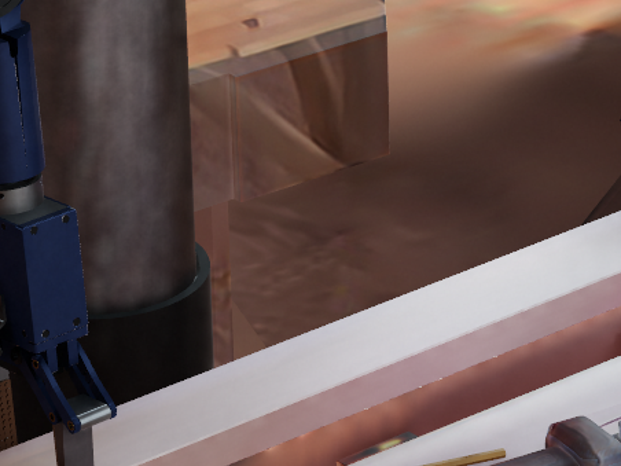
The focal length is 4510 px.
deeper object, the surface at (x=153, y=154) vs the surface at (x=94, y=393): surface at (x=153, y=154)
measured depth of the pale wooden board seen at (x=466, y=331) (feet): 9.5
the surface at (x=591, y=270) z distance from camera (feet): 9.8
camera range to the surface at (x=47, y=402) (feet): 8.8
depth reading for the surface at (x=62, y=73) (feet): 10.0
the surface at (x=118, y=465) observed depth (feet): 9.0
